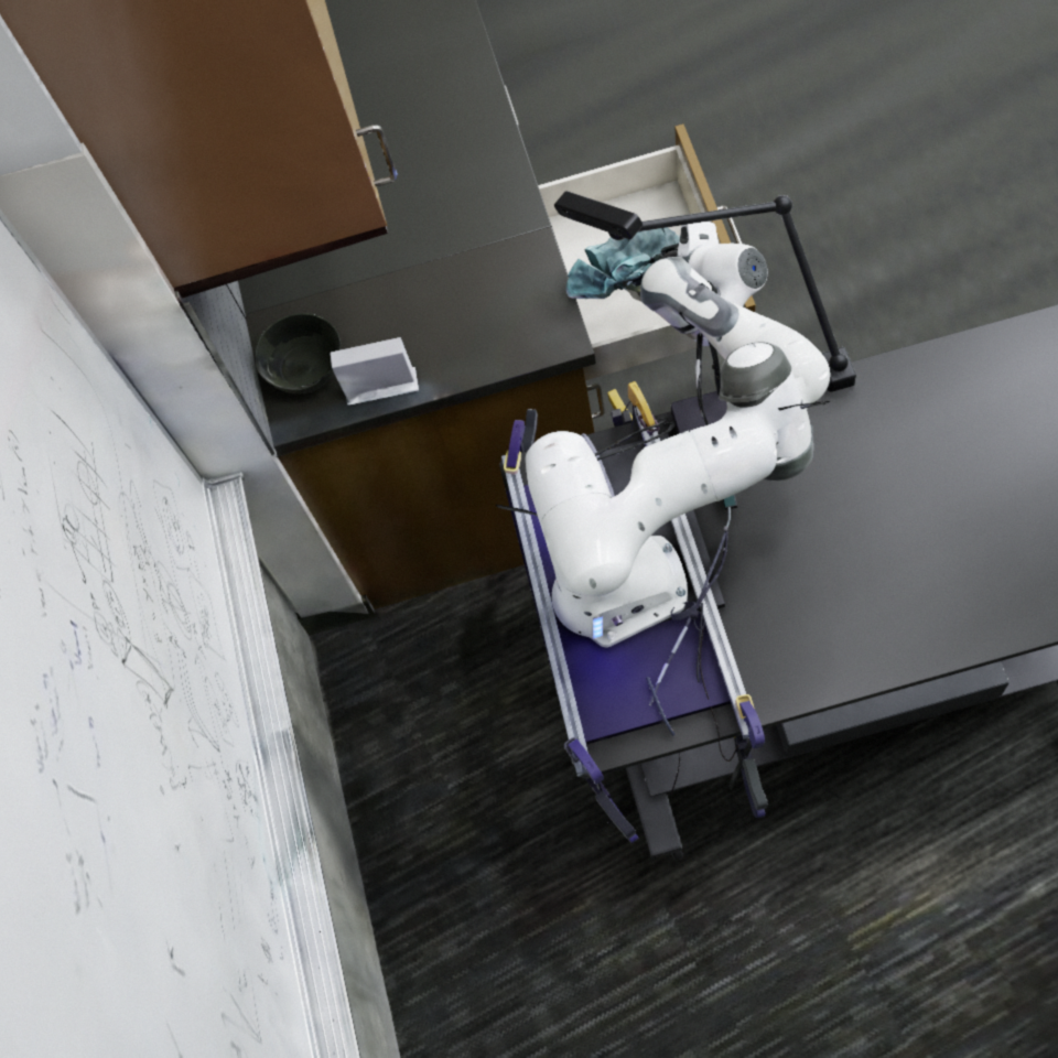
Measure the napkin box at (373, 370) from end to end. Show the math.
Real span ≈ 13.6 cm
Opposite edges: (337, 379), (410, 363)
Span in pixels = sqrt((410 - 337)^2 + (379 - 363)^2) = 75 px
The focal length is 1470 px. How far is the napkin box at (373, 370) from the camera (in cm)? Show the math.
Depth = focal length * real span / span in pixels = 1470 * 13.6 / 75 = 266.6 cm
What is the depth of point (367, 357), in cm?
264.5
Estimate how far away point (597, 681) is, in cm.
238.9
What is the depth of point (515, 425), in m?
2.52
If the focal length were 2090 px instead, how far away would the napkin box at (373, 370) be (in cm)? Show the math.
Depth = focal length * real span / span in pixels = 2090 * 13.6 / 75 = 379.0 cm
